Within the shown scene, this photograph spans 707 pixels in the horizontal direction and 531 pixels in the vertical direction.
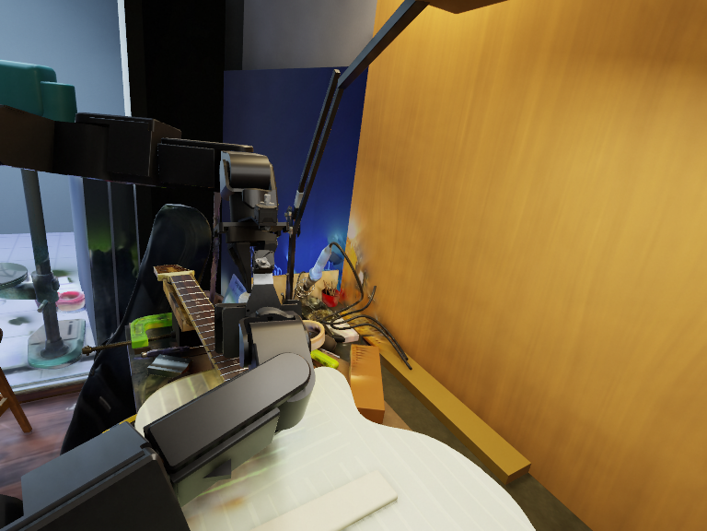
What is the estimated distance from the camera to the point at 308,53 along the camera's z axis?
1.26m

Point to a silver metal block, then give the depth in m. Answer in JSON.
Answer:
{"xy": [164, 362], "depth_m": 0.755}

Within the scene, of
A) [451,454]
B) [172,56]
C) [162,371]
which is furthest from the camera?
[172,56]

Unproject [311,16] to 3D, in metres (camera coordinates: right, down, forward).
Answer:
(-0.127, -0.753, 1.221)

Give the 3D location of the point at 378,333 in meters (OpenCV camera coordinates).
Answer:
(0.061, 0.163, 0.971)

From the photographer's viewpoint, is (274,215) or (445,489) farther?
(274,215)

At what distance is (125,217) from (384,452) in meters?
1.85

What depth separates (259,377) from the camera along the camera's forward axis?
38.2 centimetres

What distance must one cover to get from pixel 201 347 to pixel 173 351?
0.172ft

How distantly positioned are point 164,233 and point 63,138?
660 mm

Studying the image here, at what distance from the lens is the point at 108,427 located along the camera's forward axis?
1.34 m

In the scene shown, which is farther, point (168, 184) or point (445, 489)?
point (168, 184)

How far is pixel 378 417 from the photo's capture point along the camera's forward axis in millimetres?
691

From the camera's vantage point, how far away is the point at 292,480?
444 mm

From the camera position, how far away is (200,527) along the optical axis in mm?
383

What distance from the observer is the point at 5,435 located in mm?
1633

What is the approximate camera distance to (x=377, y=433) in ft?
1.73

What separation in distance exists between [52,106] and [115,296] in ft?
2.96
